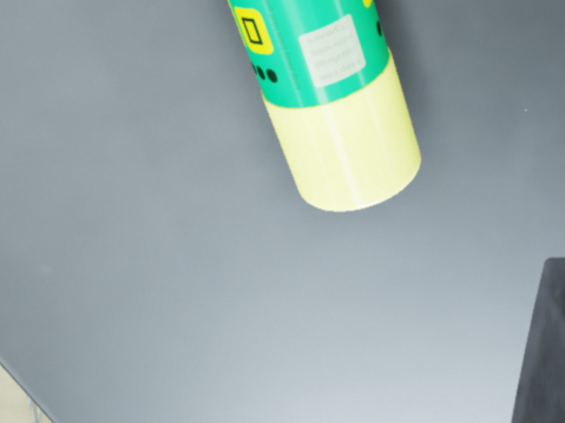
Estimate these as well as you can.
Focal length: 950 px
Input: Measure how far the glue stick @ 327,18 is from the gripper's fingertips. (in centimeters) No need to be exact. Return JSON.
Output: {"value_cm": 12}
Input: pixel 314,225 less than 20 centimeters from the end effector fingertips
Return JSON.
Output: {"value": true}
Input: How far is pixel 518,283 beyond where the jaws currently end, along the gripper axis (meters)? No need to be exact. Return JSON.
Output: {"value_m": 0.15}
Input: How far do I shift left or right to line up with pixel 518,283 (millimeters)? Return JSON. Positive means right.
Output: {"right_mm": 87}
